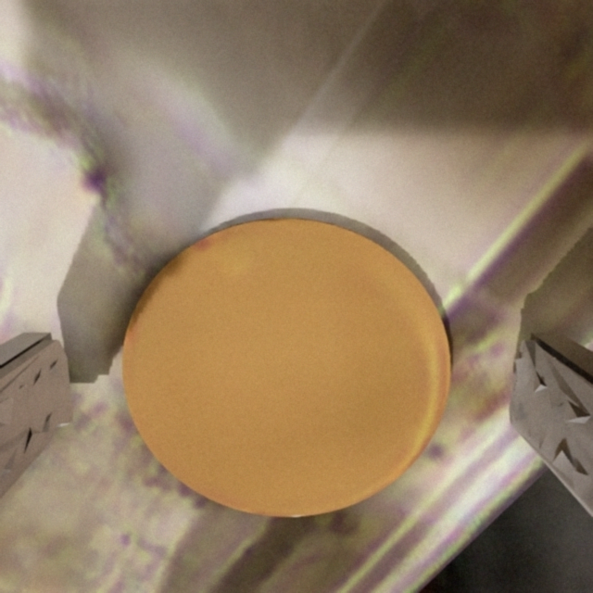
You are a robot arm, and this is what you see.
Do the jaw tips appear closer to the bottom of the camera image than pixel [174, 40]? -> Yes.
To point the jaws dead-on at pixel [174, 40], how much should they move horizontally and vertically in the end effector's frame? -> Adjust 1.7 cm to the left and 5.1 cm up.
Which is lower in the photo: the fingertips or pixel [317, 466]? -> Pixel [317, 466] is lower in the photo.
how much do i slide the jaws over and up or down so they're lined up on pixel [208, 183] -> Translate 1.3 cm to the left and 3.1 cm up.
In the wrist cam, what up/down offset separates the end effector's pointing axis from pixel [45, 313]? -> Target offset 0.9 cm up.
